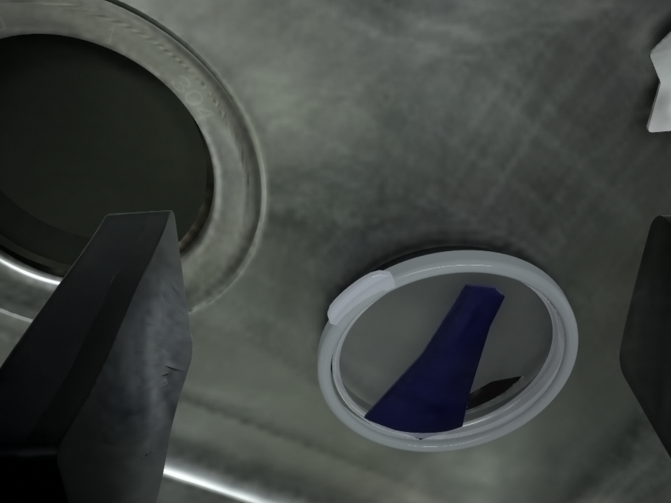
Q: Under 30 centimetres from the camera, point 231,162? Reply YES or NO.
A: YES.
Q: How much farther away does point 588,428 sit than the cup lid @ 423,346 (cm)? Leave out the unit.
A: 4.1
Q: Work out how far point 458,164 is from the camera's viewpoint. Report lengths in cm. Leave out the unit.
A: 20.2
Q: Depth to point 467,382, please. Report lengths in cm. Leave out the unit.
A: 24.4
